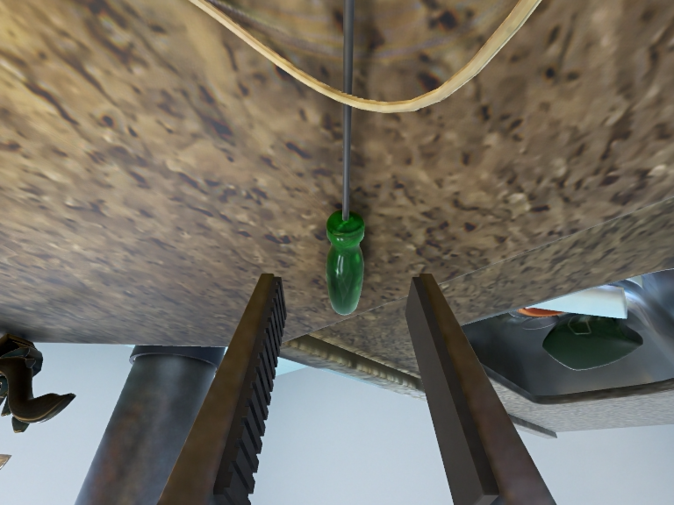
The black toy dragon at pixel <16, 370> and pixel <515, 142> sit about 364 millimetres from each other.
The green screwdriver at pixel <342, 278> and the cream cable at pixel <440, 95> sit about 114 millimetres from each other.
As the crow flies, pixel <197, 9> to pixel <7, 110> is 89 millimetres.
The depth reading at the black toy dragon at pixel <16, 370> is 220 millimetres.
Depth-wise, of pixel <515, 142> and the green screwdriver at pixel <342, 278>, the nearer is pixel <515, 142>.
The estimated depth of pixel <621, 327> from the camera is 541 millimetres.
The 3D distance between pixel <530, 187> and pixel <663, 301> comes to 475 millimetres.
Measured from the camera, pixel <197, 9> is 86 millimetres away.
